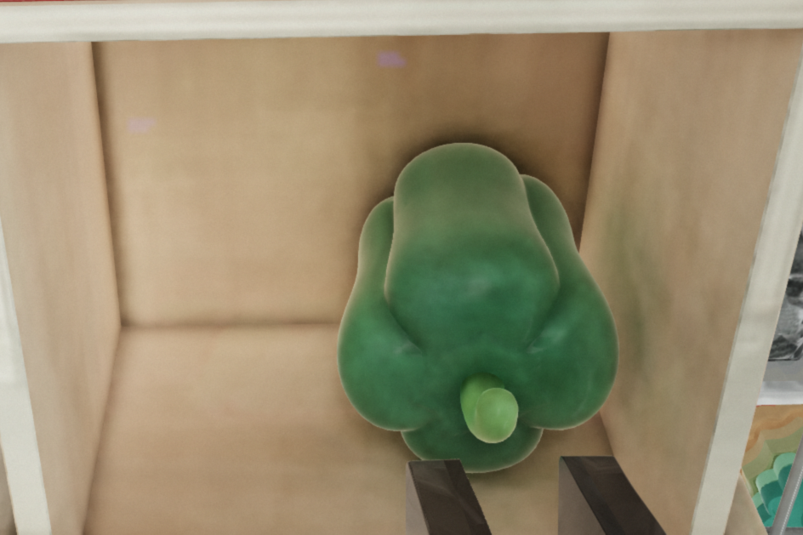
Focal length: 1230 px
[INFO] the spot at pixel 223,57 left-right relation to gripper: left
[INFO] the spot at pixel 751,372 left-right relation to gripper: right
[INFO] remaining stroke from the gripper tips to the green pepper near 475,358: 45 millimeters
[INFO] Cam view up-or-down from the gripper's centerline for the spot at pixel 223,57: up
